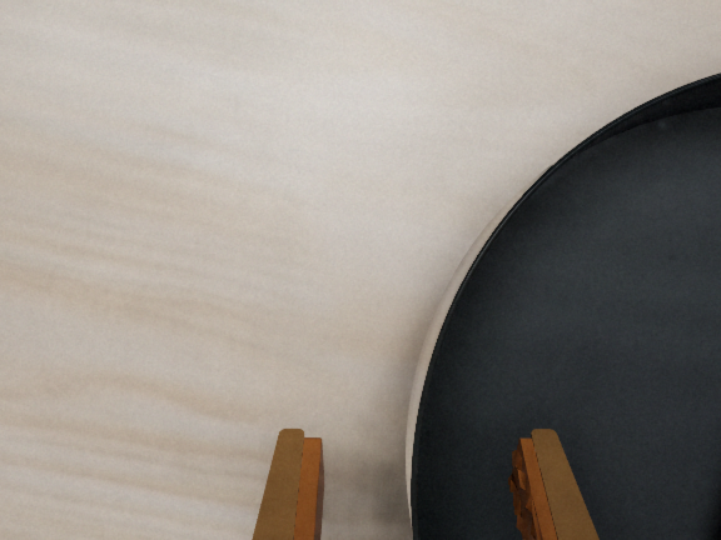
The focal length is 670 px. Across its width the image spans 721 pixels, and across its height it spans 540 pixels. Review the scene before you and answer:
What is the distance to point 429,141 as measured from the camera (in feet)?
0.490

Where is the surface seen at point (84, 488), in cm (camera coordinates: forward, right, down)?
(15.1, -6.1, 4.9)

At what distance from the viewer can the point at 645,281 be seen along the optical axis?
0.146 metres

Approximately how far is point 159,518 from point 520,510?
0.269 ft

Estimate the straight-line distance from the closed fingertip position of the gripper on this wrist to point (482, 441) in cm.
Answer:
3.4

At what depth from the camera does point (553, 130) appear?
0.149 metres

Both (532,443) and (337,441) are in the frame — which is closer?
(532,443)

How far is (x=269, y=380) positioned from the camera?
0.150 m

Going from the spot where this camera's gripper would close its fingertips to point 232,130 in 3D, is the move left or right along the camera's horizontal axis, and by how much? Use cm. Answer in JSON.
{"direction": "left", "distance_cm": 3.8}

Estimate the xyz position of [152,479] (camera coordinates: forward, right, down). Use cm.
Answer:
(15.0, -4.6, 4.7)

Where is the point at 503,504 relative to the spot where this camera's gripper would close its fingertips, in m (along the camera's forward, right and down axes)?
(0.029, 0.022, 0.018)

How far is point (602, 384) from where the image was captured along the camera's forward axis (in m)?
0.146

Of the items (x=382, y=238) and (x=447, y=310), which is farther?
(x=382, y=238)

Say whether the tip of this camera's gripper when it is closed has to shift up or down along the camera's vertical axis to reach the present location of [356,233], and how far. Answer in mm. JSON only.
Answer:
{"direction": "up", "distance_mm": 41}

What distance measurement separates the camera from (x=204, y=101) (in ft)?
0.493

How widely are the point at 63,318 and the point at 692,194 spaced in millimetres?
142

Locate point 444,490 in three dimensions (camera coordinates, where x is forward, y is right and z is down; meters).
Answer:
(0.147, 0.019, 0.048)

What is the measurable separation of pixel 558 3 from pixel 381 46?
0.133 ft

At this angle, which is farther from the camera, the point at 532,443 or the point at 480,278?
the point at 480,278

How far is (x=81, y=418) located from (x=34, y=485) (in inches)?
0.72

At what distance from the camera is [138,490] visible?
150 mm

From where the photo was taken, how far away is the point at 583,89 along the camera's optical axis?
149 millimetres

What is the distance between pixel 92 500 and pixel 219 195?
74 millimetres

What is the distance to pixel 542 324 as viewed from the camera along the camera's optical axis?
0.147 meters

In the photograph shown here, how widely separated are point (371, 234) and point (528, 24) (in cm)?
5.8
